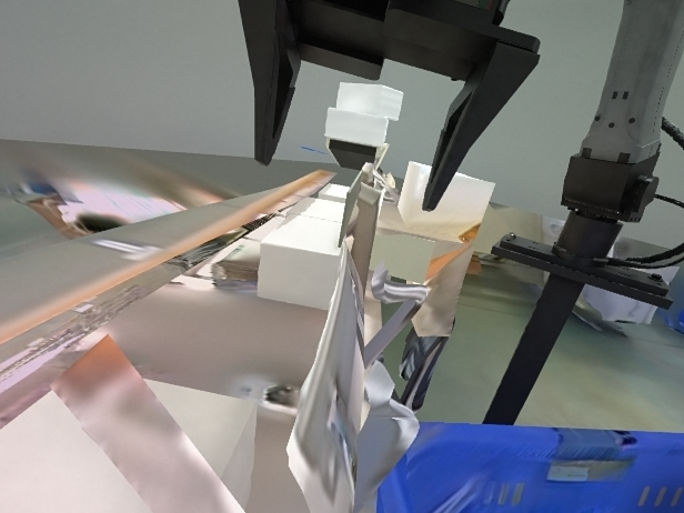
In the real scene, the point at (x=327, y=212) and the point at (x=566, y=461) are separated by 16.9 inches, point to point.
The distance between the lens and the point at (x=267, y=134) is 6.9 inches.
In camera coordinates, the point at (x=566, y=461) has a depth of 13.7 inches.
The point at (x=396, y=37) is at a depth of 6.7 inches.
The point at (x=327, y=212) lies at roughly 20.3 inches from the camera.
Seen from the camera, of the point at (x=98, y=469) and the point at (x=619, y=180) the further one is the point at (x=619, y=180).
